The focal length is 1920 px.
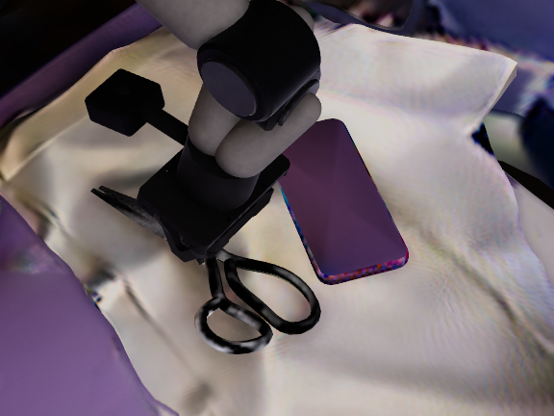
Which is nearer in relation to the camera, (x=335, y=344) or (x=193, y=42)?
(x=193, y=42)

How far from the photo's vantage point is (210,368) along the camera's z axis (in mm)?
1415

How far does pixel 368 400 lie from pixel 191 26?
324mm

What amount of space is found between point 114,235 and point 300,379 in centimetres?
20.3

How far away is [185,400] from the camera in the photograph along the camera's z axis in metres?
1.399

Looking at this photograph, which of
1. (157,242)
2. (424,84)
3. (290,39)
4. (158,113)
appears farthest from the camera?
(424,84)

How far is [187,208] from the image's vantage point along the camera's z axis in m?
1.363

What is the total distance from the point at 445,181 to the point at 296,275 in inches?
6.61

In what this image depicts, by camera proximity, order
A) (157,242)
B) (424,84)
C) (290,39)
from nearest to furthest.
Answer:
(290,39)
(157,242)
(424,84)

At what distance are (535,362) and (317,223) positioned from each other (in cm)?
19.9

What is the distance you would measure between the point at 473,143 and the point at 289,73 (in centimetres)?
36.4

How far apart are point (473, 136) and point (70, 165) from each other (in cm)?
32.7

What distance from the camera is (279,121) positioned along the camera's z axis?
1.299 m

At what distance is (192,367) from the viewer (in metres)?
1.416

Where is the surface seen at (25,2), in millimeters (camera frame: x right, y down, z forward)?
(-261, -213, 2001)

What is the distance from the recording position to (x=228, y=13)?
48.52 inches

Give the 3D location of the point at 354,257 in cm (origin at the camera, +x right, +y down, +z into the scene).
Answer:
(5.9, 3.7, 145.4)

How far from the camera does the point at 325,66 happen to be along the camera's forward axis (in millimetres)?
1595

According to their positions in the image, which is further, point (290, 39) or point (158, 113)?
point (158, 113)

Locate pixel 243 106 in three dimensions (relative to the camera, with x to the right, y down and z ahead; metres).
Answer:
(-0.021, -0.065, 1.241)

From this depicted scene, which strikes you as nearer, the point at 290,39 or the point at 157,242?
the point at 290,39

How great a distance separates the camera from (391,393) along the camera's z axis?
139.6 cm

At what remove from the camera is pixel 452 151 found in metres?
1.555
